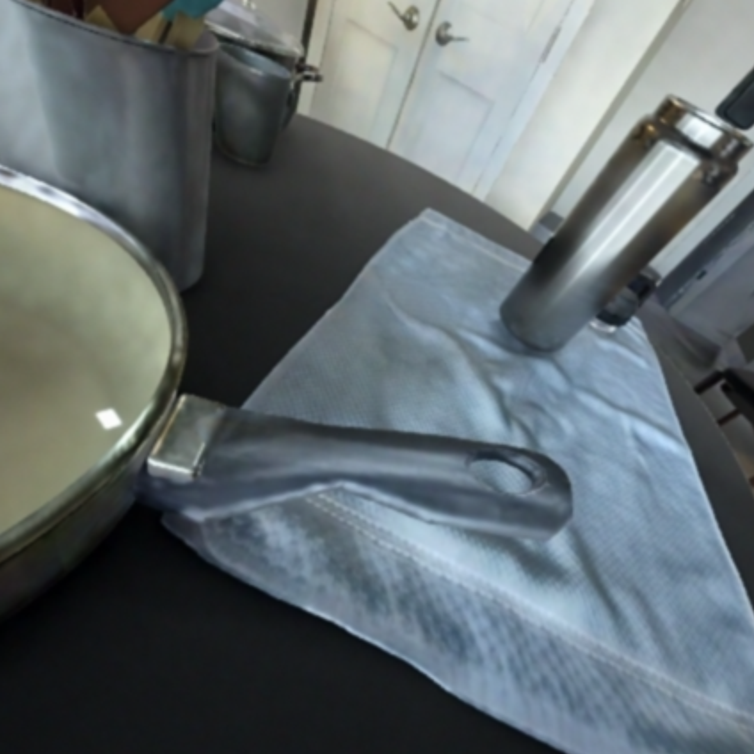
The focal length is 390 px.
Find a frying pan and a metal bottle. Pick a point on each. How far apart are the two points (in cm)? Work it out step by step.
Frying pan: at (207, 466), depth ≈ 16.6 cm
Metal bottle: at (653, 178), depth ≈ 30.0 cm
Gap in the image plane ≈ 35.4 cm
Depth gap = 30.0 − 16.6 = 13.4 cm
Straight-line distance = √(gap in the image plane² + depth gap²) = √(35.4² + 13.4²) = 37.9 cm
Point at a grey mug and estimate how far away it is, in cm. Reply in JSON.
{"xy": [240, 118], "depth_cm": 48.1}
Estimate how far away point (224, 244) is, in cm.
38.8
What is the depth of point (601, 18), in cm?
131.3
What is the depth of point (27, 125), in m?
0.210
